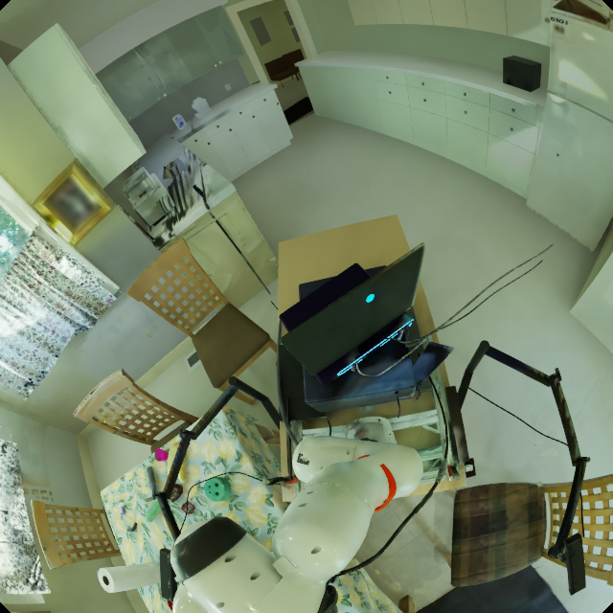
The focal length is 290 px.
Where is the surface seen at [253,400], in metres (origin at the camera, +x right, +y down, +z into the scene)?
(-0.348, 0.617, 1.832)

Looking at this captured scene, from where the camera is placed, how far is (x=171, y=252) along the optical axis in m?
1.438

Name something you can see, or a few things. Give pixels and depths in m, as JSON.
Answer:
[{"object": "laptop", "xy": [334, 330], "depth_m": 0.668}, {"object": "wooden chair", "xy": [485, 544], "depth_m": 0.734}, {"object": "green ribbed cylinder", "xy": [217, 491], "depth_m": 0.875}]

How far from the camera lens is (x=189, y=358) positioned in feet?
7.254

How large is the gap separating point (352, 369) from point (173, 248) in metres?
1.165

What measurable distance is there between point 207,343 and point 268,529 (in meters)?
1.090

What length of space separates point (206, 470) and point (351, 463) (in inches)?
32.28

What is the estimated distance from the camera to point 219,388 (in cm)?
152.7

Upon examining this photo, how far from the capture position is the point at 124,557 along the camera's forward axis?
80.5cm

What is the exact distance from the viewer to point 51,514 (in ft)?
2.981

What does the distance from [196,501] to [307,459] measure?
2.479 feet

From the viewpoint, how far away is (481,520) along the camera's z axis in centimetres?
79.8

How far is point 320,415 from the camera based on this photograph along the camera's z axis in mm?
913

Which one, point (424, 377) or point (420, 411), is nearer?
point (424, 377)

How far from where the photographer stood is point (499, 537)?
72.6 cm

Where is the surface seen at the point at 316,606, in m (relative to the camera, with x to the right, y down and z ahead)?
(0.011, 0.320, 0.195)

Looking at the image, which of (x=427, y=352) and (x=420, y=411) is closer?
(x=427, y=352)

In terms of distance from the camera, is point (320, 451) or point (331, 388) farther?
point (331, 388)
